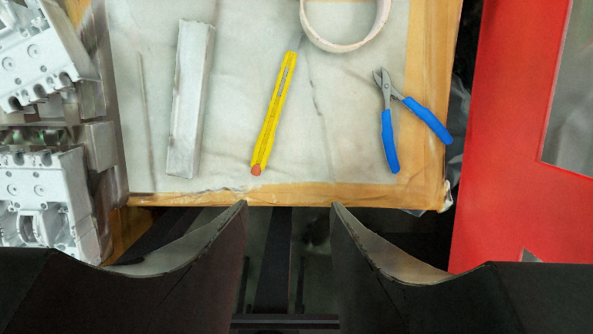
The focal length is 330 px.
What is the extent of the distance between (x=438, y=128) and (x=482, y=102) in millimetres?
53

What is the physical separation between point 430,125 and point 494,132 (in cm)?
6.4

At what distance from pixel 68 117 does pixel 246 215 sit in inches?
10.82

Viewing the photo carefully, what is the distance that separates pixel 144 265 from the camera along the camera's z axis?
0.07 m

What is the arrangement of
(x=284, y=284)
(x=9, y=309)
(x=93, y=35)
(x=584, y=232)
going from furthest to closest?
1. (x=284, y=284)
2. (x=93, y=35)
3. (x=584, y=232)
4. (x=9, y=309)

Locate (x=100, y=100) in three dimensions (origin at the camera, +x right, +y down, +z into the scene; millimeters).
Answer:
(-208, -71, 347)

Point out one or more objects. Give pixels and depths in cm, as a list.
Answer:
- light grey block [195,52]: 34.3 cm
- blue handled pliers [389,136]: 37.7 cm
- tape roll [381,20]: 32.2 cm
- yellow utility knife [260,158]: 38.8 cm

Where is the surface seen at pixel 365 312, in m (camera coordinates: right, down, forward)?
(0.018, 0.037, 0.083)

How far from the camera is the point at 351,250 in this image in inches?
3.91

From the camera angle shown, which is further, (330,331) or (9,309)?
(330,331)

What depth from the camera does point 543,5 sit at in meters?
0.27

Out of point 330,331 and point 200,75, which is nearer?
point 200,75

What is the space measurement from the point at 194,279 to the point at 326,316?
0.41m

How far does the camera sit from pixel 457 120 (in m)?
0.92

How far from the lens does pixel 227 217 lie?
0.379 feet

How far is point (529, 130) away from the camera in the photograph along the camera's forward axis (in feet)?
0.95

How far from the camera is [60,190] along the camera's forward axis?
0.977ft

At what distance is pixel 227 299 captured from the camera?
0.12m
